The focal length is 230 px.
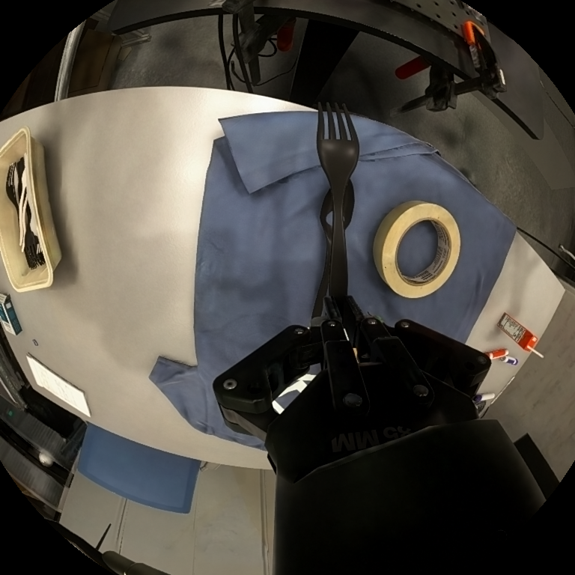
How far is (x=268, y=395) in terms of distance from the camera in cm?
7.7

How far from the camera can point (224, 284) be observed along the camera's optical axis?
0.825ft

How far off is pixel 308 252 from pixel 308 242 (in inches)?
0.45

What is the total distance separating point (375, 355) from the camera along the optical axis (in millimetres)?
99

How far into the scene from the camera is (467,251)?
0.252 m

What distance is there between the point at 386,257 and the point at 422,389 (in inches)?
7.09

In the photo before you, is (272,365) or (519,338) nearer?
(272,365)

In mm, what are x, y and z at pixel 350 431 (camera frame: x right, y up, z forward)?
(20, -46, 62)

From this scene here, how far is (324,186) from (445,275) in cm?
18.1

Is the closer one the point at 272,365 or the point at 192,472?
the point at 272,365

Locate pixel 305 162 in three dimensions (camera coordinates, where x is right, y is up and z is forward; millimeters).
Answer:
(17, 116, 194)

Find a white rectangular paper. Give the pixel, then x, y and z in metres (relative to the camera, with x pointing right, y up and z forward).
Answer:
[40,370], at (-0.624, -0.209, 0.314)

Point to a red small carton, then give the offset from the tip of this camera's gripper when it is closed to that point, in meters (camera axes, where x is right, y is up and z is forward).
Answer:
(512, 326), offset (0.394, -0.058, 0.121)

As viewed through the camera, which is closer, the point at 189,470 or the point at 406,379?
the point at 406,379

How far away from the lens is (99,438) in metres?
0.509

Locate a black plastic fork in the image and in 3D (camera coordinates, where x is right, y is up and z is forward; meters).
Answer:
(338, 162), at (0.032, 0.078, 0.128)

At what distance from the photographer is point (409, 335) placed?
0.109 metres

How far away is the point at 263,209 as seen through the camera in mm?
217

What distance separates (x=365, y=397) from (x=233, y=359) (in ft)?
0.865

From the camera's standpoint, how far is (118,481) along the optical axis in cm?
45.5
